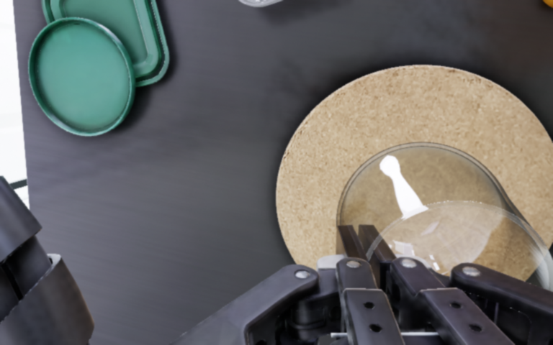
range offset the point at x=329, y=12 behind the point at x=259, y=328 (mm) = 134
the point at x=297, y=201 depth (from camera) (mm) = 253
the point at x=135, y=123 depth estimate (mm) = 276
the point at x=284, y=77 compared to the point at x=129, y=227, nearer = point at x=284, y=77
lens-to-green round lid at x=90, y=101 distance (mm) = 270
